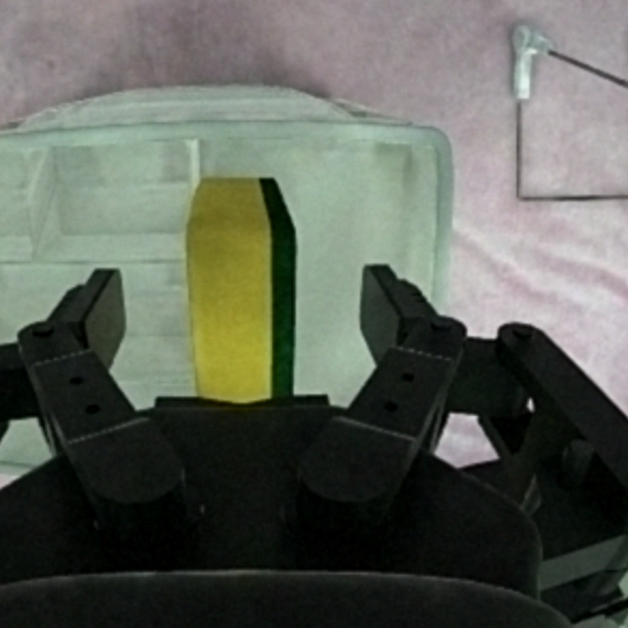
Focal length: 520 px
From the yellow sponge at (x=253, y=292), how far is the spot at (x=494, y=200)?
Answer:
35 cm
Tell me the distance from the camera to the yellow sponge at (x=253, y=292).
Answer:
14 cm
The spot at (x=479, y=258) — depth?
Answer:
45 cm
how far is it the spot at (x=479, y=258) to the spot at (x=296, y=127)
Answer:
33 cm
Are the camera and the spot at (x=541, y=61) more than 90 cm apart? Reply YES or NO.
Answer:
NO
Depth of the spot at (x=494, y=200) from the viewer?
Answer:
42 cm
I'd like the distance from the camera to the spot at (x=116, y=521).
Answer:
6 cm
